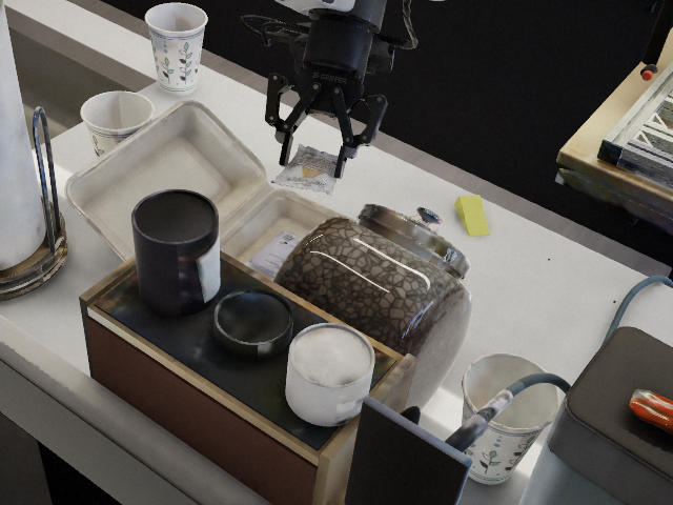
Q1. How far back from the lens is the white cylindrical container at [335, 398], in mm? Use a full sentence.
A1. The camera depth at the white cylindrical container at [335, 398] is 618 mm.

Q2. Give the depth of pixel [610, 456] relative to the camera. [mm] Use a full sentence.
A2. From where the picture was taken, pixel [610, 456] is about 634 mm away.

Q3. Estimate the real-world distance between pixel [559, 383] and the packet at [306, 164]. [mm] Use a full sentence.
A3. The actual distance between pixel [559, 383] and the packet at [306, 164] is close to 423 mm.

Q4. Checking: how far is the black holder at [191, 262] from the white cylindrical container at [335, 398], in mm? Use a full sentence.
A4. The vector from the black holder at [191, 262] to the white cylindrical container at [335, 398] has a length of 158 mm.

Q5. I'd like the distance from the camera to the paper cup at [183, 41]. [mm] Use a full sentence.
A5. The range from the camera to the paper cup at [183, 41] is 1233 mm.

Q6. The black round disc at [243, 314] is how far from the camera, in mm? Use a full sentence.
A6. The distance between the lens and the black round disc at [243, 314] is 697 mm.

